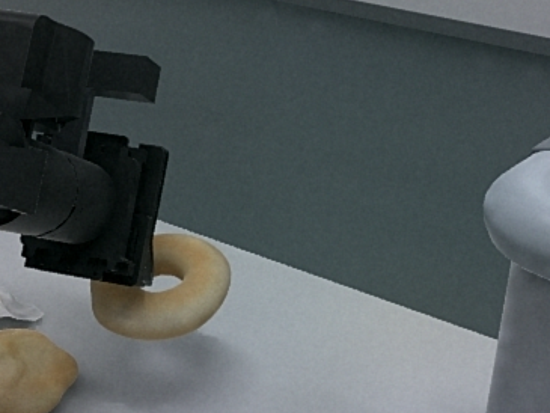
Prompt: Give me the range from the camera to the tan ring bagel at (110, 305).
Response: 60.0cm

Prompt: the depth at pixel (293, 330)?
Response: 77.3cm

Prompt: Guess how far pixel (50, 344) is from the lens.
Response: 68.8cm

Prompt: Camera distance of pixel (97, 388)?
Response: 69.3cm

